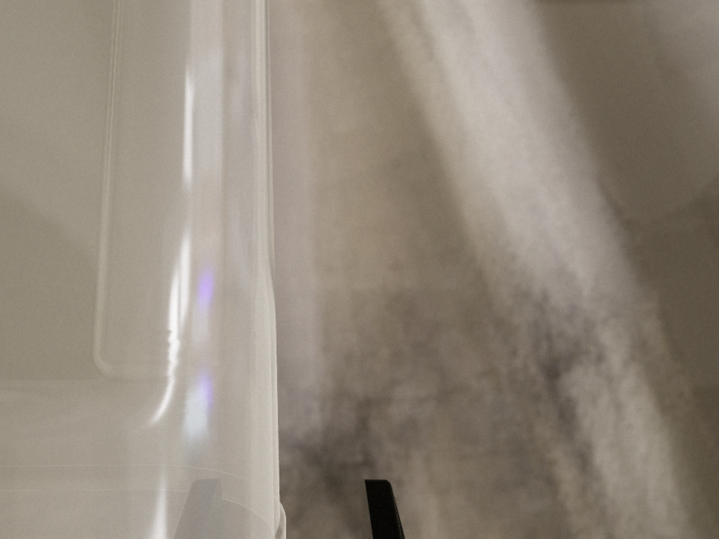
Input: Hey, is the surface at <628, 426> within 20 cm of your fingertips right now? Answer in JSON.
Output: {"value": true}
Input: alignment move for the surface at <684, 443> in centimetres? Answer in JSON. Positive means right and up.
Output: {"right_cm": 11.8, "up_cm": 0.9}
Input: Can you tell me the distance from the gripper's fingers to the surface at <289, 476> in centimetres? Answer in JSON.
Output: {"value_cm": 3.2}
